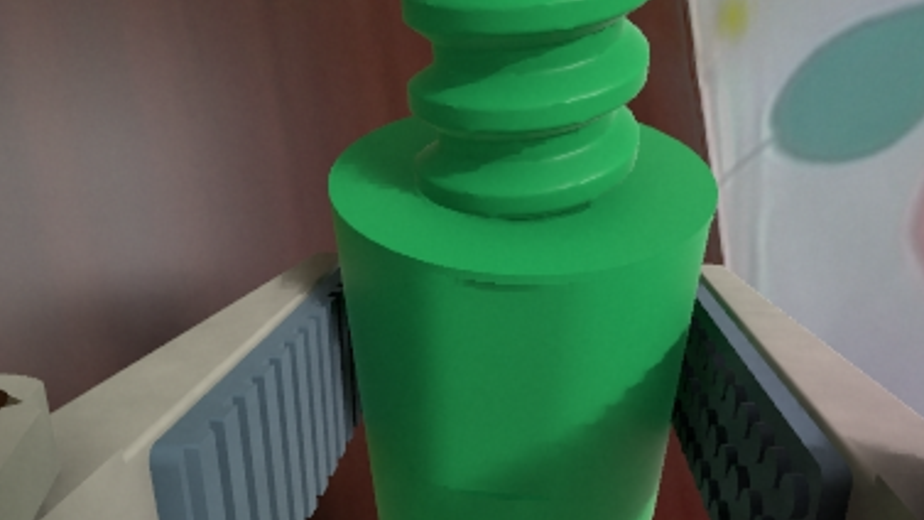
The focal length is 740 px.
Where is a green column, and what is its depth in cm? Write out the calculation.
Pixel: (523, 386)
Edges: (348, 318), (691, 318)
Apparent span = 691 - 348 = 343 px
Physical span ≈ 3.6 cm
Distance = focal length * physical span / apparent span = 740 * 3.6 / 343 = 7.8 cm
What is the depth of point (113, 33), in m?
0.171
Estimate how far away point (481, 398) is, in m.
0.076
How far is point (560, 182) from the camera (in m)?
0.071
